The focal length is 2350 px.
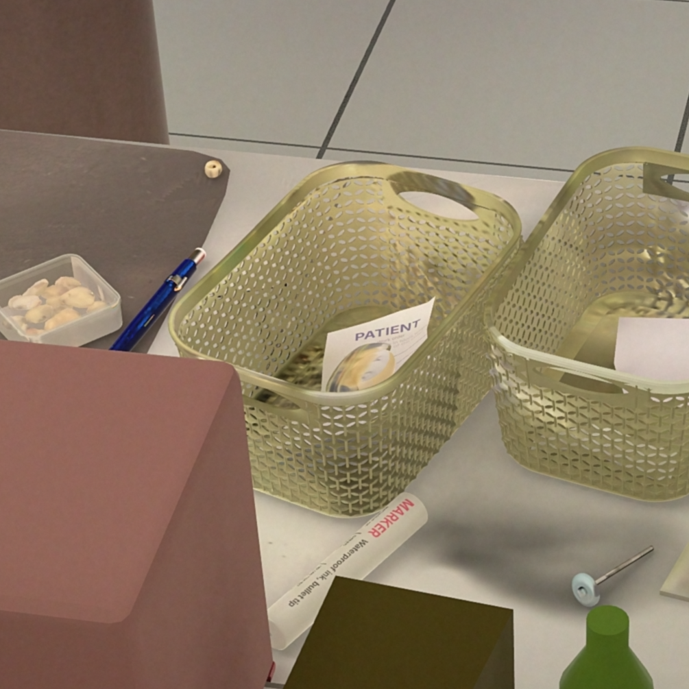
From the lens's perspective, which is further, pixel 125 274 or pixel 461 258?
pixel 125 274

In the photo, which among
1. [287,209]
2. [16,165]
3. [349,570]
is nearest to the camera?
[349,570]

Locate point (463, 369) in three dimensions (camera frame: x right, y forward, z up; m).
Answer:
(0.056, 1.102, -0.012)

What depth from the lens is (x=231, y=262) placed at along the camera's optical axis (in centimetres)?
111.1

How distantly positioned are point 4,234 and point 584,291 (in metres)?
0.32

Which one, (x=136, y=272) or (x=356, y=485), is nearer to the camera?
(x=356, y=485)

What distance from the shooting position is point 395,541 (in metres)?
1.05

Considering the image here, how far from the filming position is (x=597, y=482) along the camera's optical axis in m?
1.09

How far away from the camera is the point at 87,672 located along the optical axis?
31.93 inches

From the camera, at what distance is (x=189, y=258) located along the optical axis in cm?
123.8

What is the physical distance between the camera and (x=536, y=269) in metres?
1.13

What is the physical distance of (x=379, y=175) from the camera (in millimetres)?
1165

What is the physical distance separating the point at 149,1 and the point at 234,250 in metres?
0.61

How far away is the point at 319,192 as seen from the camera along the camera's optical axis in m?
1.16

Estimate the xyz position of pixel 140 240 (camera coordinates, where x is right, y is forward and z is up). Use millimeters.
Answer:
(-110, 1270, 56)

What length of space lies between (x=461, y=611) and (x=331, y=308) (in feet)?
1.06

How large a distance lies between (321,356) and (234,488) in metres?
0.27
